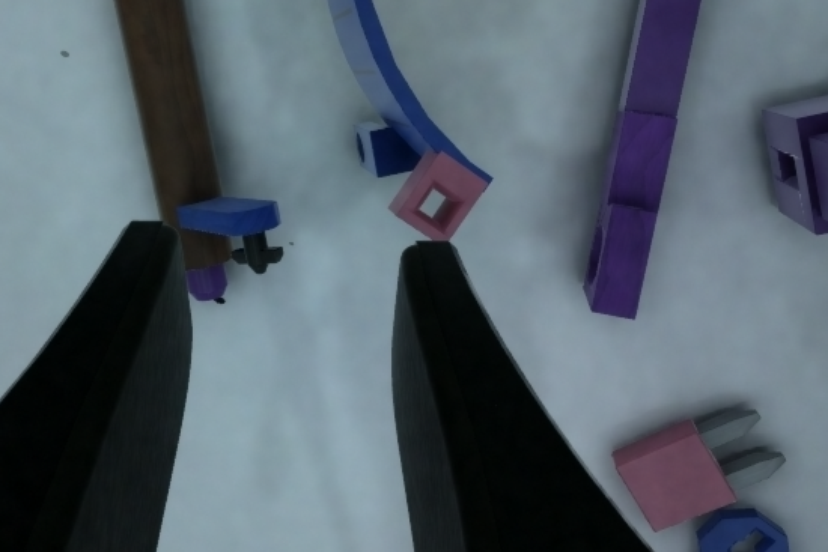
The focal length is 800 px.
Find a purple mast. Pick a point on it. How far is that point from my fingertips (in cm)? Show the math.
Where the fingertips would meet: pixel (293, 285), depth ≈ 10.4 cm
Purple mast: pixel (622, 181), depth ≈ 25.9 cm
Forward = object depth − fingertip depth = 25.9 − 10.4 = 15.5 cm
Right of the fingertips ≈ 10.0 cm
Down from the fingertips ≈ -1.9 cm
Distance = √(forward² + right² + down²) = √(15.5² + 10.0² + (-1.9)²) = 18.5 cm
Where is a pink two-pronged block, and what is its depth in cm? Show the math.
Location: (679, 453)
Edges: (682, 421), (719, 507)
Size in the image = √((719 − 682)² + (507 − 421)²) = 94 px
True size ≈ 3.2 cm
Depth = focal length × true size / size in the image = 800 × 3.2 / 94 = 27.2 cm
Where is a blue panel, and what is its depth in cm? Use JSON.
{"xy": [422, 151], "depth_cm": 25.3}
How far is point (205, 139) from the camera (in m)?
0.303
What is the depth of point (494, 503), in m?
0.065
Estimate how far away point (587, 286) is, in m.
0.281
